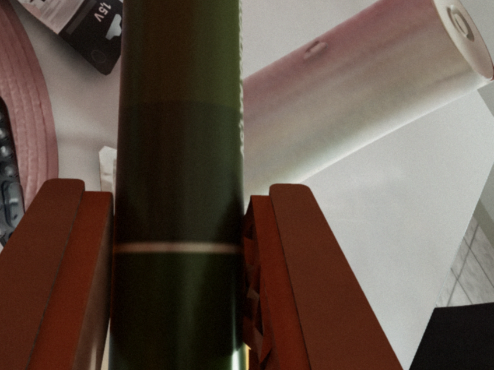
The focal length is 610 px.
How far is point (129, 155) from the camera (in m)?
0.064
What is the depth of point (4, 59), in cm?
37.5
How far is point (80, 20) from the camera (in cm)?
42.1
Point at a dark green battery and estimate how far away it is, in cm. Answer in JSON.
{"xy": [163, 83], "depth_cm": 6.3}
